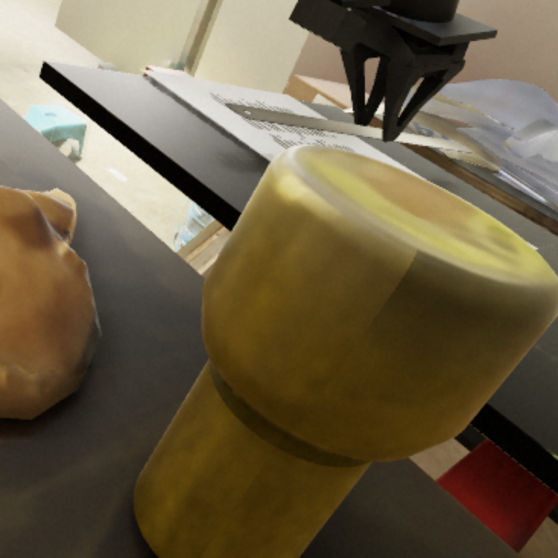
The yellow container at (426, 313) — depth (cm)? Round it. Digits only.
12
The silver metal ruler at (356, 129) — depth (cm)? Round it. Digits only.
54
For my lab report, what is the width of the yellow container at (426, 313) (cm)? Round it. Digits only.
6
